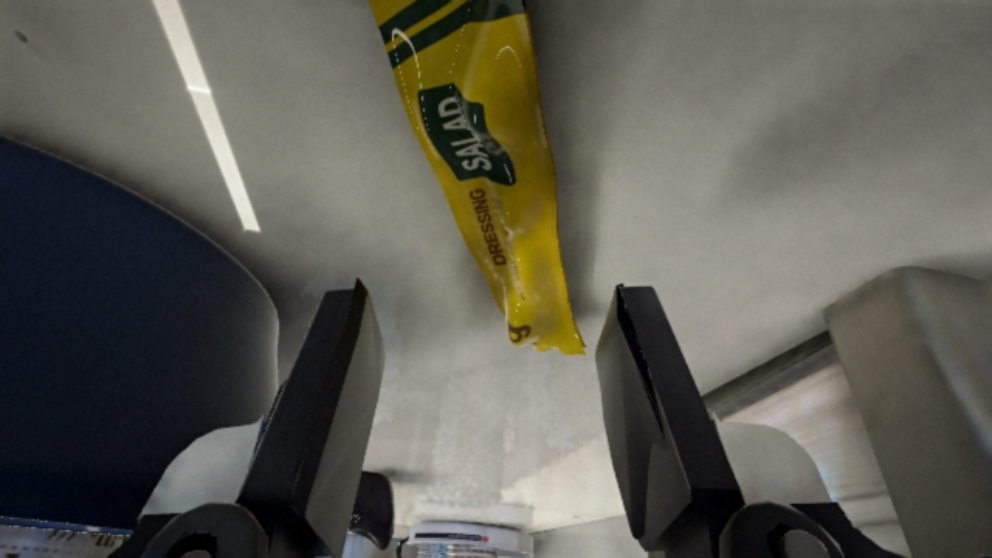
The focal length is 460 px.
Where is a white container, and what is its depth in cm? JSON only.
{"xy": [470, 533], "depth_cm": 74.1}
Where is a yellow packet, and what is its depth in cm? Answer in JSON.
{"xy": [471, 123], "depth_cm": 7.0}
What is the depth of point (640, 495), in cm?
6.7
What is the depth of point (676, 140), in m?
0.084
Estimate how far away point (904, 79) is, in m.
0.071
